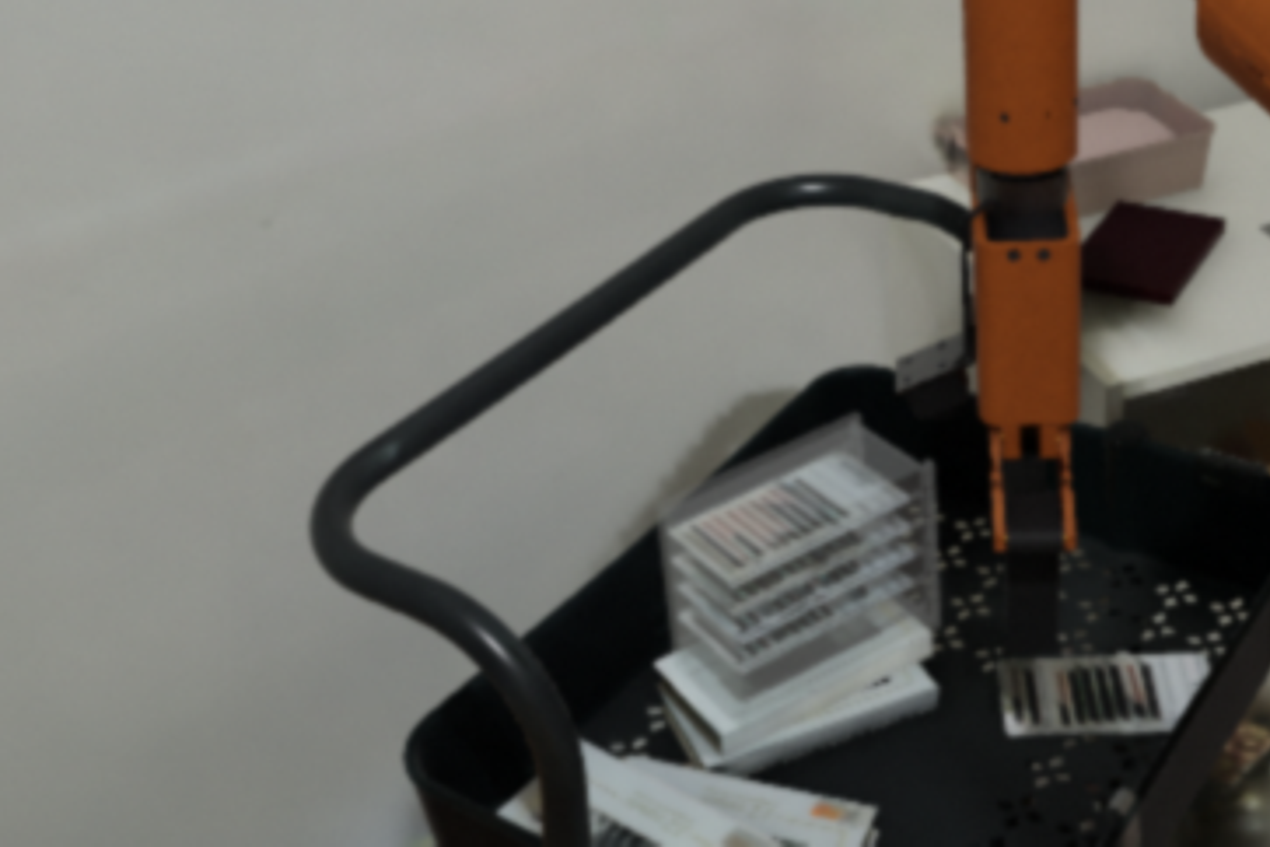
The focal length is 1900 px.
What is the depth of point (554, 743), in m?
0.69
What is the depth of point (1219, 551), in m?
0.95
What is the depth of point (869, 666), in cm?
87.8
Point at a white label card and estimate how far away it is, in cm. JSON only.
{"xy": [1103, 687], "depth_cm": 88.6}
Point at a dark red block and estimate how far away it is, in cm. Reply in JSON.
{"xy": [1138, 264], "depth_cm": 116.7}
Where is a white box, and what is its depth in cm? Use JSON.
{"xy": [687, 705], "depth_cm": 87.5}
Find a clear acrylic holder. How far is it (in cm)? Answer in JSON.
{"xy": [823, 596], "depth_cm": 84.2}
